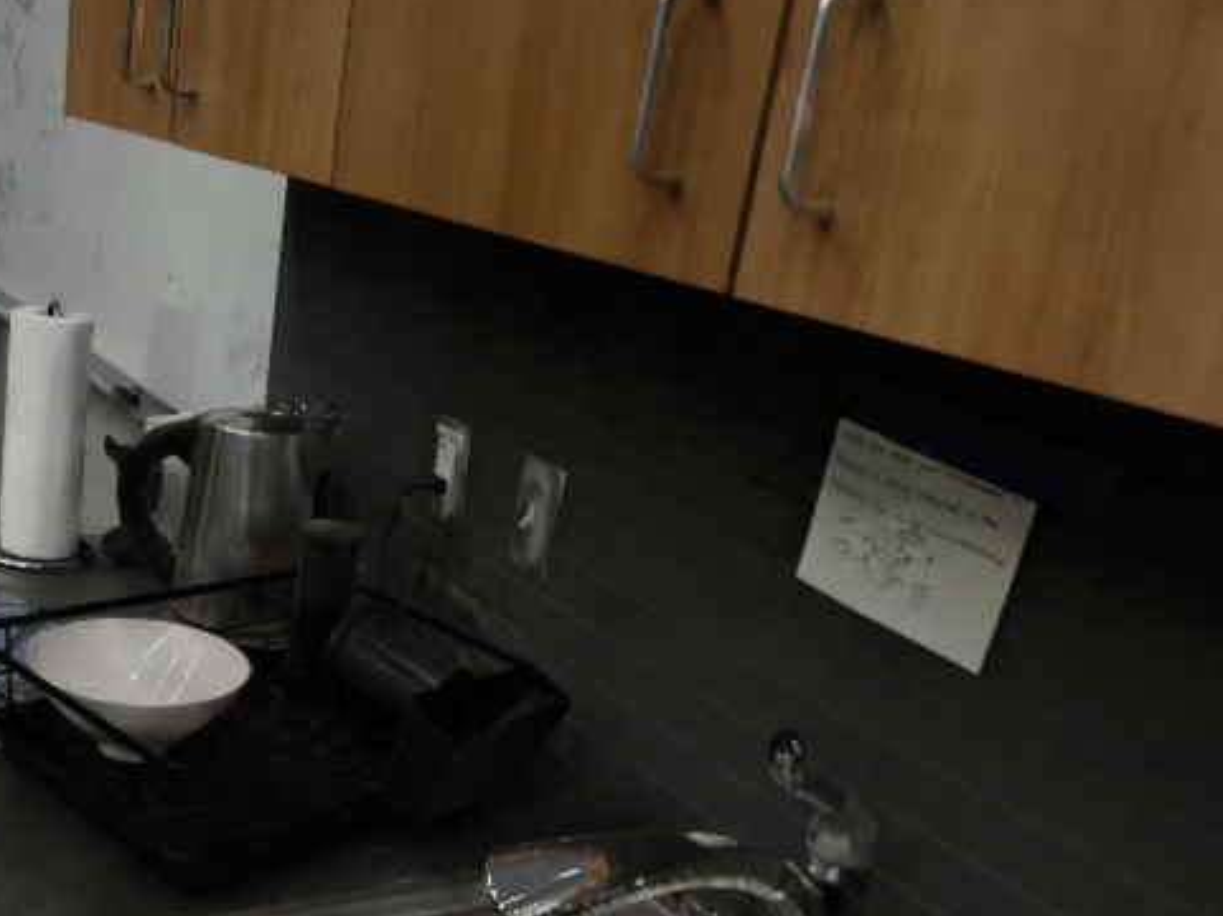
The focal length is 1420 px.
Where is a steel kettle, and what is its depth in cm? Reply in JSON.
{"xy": [237, 522], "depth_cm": 148.8}
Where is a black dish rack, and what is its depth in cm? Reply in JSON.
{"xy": [222, 828], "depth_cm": 113.6}
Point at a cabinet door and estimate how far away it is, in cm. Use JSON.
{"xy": [280, 41], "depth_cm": 115.6}
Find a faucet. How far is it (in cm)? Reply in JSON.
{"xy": [842, 815], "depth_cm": 89.0}
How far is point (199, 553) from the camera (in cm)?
150.9
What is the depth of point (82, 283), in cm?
302.7
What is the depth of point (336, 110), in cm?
108.0
